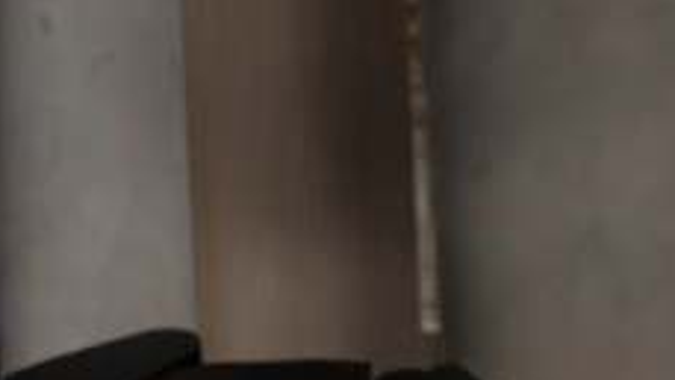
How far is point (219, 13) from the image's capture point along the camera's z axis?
0.808ft

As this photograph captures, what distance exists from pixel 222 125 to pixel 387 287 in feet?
0.30

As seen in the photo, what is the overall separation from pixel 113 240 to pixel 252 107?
0.10m

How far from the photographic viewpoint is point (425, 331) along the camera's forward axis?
8.72 inches

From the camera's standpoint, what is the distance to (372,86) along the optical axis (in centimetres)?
23.2

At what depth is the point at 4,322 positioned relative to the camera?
28.4 cm

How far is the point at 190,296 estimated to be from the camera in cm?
26.7

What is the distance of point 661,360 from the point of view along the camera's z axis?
233 millimetres

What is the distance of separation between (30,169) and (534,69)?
0.23 metres

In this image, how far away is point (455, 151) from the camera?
25.2 centimetres

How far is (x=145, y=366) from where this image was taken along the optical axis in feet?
0.52

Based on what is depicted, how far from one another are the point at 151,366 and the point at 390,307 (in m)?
0.10

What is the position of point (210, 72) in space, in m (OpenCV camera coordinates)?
(-0.054, -0.047, 0.245)

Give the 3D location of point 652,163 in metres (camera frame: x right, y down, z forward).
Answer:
(0.108, -0.008, 0.239)

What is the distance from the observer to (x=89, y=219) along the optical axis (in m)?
0.28

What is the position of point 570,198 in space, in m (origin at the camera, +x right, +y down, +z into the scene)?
(0.083, 0.005, 0.243)
